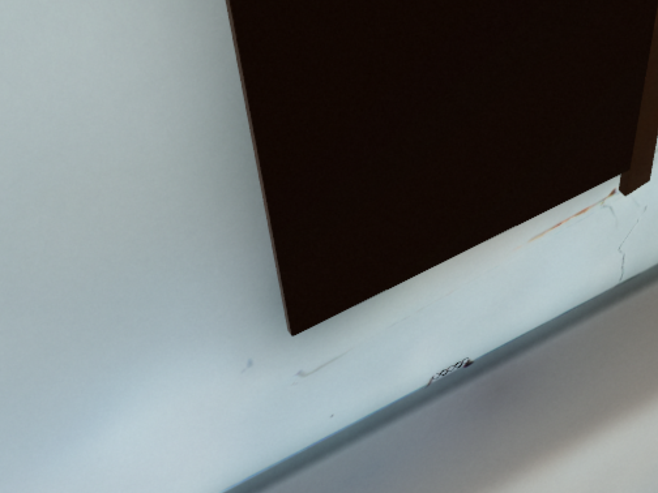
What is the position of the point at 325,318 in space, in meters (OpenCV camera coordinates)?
(-0.004, 0.082, 1.297)

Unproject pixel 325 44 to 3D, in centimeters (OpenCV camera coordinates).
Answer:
(-0.3, -17.9, 102.7)

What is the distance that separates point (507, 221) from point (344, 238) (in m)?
0.235

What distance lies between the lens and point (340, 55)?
104.4cm

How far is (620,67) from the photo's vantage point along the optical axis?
1.267 meters

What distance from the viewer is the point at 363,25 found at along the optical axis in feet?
3.396

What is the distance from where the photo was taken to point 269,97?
103.3 centimetres

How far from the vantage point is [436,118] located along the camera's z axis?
116.8cm

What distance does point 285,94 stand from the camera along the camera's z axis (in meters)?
1.041

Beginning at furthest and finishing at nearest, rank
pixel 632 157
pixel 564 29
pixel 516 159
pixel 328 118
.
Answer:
1. pixel 632 157
2. pixel 516 159
3. pixel 564 29
4. pixel 328 118

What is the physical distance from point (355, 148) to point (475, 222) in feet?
0.801

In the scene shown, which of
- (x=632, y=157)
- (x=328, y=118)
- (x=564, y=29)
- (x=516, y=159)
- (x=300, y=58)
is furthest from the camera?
(x=632, y=157)

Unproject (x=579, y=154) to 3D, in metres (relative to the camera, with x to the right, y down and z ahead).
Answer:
(0.287, -0.106, 1.336)

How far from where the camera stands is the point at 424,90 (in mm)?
1132

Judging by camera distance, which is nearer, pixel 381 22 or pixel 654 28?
pixel 381 22

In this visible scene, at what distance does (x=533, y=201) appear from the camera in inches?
53.23

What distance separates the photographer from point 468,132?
120.8 cm

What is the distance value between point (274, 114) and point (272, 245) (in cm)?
17.8

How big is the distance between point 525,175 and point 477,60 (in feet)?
0.692

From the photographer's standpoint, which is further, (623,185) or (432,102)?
(623,185)

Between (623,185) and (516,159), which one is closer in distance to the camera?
(516,159)

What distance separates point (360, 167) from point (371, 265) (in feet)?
0.507

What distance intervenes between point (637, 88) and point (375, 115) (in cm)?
35.9
